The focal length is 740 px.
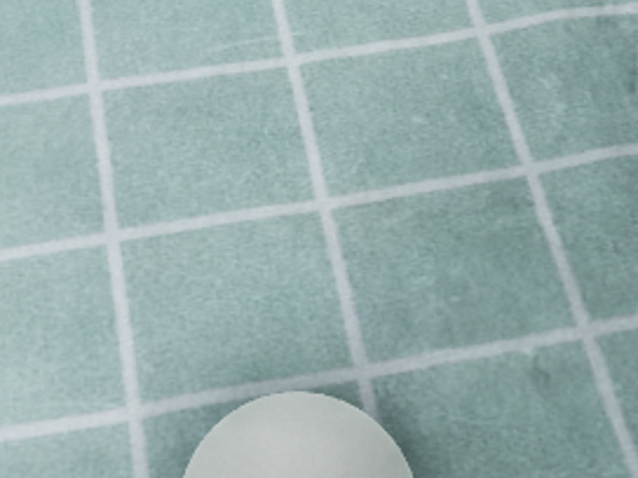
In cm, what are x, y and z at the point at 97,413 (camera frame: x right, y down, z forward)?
(-4.6, 3.6, 14.7)

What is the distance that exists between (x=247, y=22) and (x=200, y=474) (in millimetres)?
119

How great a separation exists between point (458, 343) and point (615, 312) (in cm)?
3.4

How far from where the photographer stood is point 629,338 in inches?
6.18

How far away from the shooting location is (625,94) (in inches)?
7.26

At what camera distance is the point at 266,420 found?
113 mm

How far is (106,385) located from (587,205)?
0.369 ft

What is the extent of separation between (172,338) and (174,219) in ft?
0.091

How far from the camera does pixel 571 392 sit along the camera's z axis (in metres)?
0.153

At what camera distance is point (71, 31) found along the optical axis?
0.605 feet

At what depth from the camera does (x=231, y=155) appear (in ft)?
0.566

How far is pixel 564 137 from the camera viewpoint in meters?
0.178

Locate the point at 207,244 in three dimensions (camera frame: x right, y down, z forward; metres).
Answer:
(-0.025, 0.002, 0.162)

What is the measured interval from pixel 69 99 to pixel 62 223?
32 mm

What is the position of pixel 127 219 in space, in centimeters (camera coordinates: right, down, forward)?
(-4.3, -0.4, 16.4)

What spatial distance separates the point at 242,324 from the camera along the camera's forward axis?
0.508 feet

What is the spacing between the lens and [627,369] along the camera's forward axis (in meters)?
0.155

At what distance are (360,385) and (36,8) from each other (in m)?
0.124
